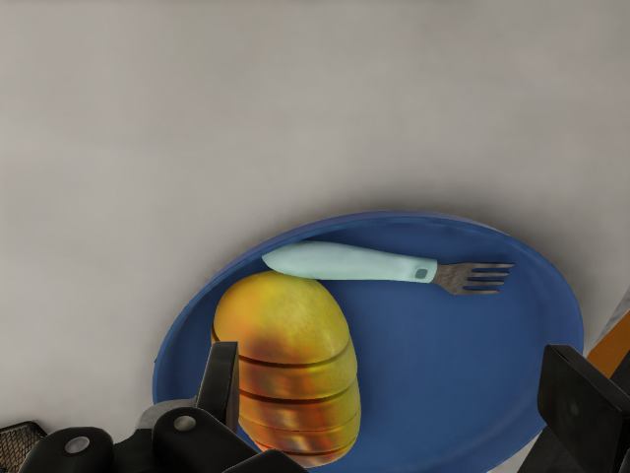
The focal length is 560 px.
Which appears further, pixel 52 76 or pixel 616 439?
pixel 52 76

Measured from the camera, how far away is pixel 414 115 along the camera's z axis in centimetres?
25.3

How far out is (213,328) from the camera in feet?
0.978

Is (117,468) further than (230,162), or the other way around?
(230,162)

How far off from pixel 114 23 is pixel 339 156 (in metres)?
0.110

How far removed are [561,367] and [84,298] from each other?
0.784ft

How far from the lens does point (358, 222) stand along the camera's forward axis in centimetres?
25.5

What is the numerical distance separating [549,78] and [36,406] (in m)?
0.336

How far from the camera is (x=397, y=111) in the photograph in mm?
251

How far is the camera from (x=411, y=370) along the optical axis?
0.344 metres

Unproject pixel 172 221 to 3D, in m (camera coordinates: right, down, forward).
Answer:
(-0.070, -0.007, 0.273)

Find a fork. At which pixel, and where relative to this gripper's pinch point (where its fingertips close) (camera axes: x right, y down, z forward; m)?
(358, 263), offset (0.002, -0.021, 0.114)

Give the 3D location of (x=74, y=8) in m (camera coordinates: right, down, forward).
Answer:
(-0.093, -0.088, 0.215)

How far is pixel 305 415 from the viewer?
11.83 inches

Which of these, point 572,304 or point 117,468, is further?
point 572,304

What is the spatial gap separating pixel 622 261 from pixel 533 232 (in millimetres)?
63

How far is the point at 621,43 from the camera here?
0.798 feet

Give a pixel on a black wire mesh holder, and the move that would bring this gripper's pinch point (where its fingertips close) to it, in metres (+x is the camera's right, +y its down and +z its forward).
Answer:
[31,424], offset (-0.194, 0.080, 0.172)

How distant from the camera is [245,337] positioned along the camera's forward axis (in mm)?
278
